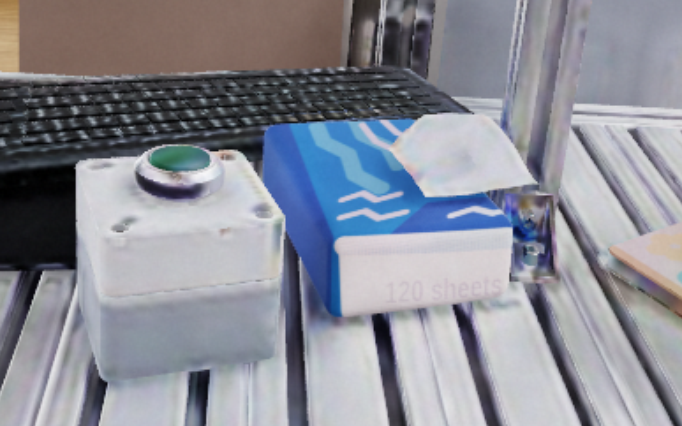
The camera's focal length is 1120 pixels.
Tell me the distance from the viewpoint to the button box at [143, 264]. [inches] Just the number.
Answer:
17.5
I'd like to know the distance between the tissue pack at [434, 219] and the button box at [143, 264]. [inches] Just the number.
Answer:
5.7
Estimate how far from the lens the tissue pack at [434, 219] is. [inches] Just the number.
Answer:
20.6
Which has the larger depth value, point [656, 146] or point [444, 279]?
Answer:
point [656, 146]
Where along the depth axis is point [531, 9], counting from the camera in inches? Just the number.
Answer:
21.0
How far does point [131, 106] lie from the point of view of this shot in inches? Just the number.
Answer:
25.9
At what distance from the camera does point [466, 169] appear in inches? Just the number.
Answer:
21.7
